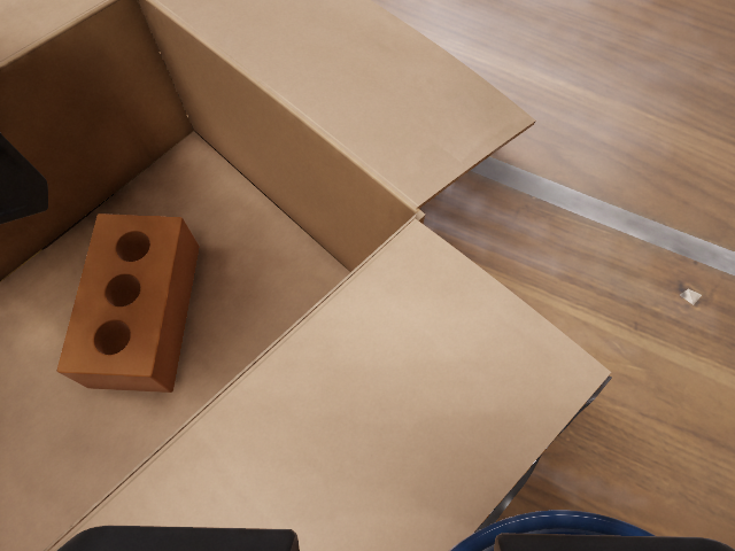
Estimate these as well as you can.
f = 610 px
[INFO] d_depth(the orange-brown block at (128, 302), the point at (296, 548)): 330 mm.
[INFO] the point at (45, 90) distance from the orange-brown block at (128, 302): 130 mm.
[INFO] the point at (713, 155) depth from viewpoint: 440 mm.
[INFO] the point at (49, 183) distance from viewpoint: 377 mm.
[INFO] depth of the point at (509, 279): 403 mm.
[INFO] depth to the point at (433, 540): 201 mm.
